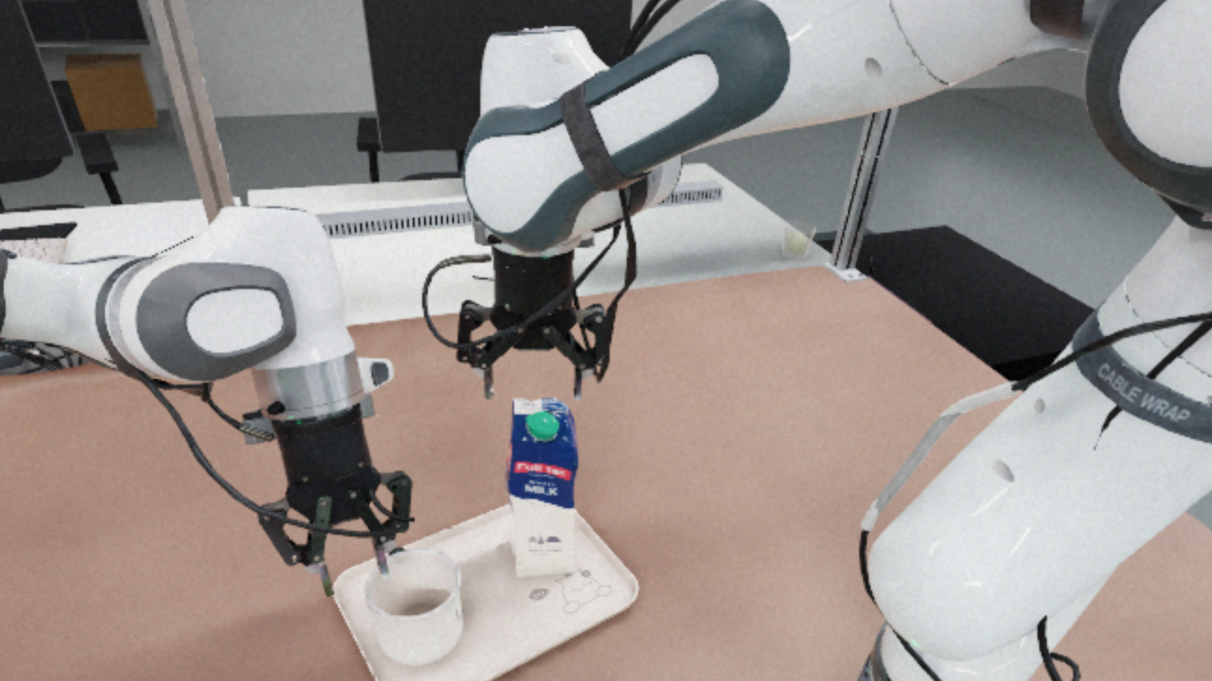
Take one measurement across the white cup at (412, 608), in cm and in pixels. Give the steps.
Physical size ≈ 12.1 cm
Edges: (412, 548), (412, 665)
Size in the image = 665 - 548 = 117 px
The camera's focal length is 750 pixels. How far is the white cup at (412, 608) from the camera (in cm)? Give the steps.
Depth = focal length · physical size / size in the image = 750 · 12.1 / 117 = 77.6 cm
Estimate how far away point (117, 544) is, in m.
0.904
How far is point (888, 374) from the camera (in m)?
1.349
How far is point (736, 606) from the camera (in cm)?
90.2
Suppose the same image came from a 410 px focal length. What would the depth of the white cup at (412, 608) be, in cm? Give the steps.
Depth = focal length · physical size / size in the image = 410 · 12.1 / 117 = 42.4 cm
